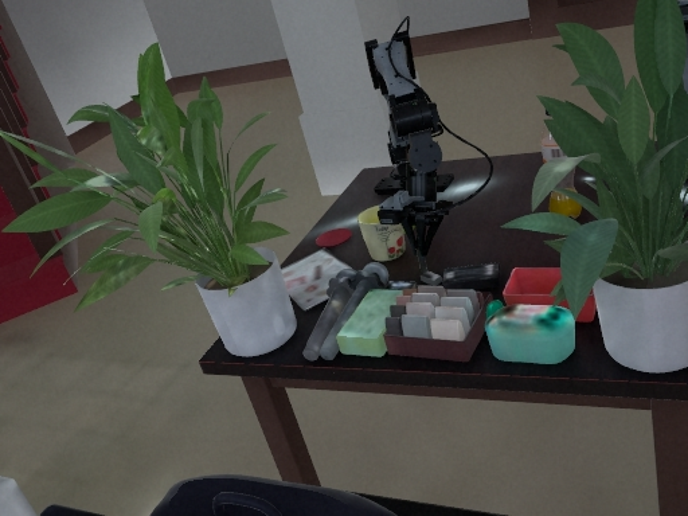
Which has the larger depth value, the spot at pixel (632, 243) or the light green block at (360, 336)?
Answer:
That would be the light green block at (360, 336).
Which has the larger depth value, the spot at pixel (675, 192) or the reddish-brown tray at (393, 348)?
Answer:
That would be the reddish-brown tray at (393, 348).
Which has the larger depth value, the spot at pixel (441, 188) or the spot at pixel (75, 215)?
Answer:
That would be the spot at pixel (441, 188).
